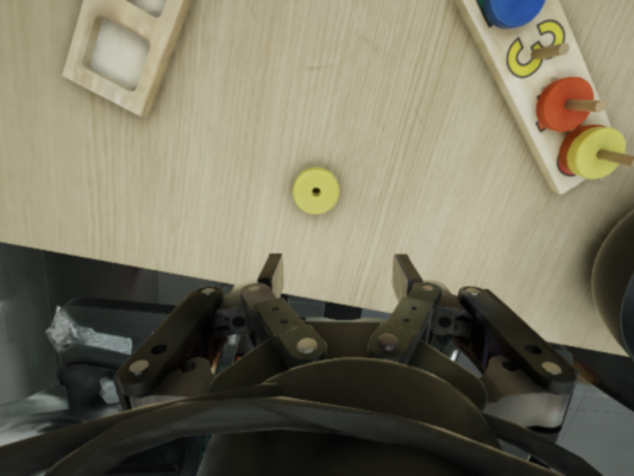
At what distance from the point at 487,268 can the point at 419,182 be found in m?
0.105

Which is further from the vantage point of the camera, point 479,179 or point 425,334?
point 479,179

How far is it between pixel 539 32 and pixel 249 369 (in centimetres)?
28.3

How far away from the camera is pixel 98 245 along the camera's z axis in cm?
30.4

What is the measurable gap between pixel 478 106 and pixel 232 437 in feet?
0.917

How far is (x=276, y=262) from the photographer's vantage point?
0.613 feet

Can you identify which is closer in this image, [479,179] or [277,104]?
[277,104]

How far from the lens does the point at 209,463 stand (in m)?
0.071

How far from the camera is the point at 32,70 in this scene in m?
0.257

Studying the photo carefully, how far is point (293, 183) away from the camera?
28.7cm

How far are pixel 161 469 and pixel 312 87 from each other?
0.393 metres

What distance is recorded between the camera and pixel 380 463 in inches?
2.15

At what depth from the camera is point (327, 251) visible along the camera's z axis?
0.309m

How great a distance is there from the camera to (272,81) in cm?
26.0

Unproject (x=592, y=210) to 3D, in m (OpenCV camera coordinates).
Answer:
(0.239, -0.024, 0.298)

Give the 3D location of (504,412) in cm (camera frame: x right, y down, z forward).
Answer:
(5.7, 5.3, 10.6)
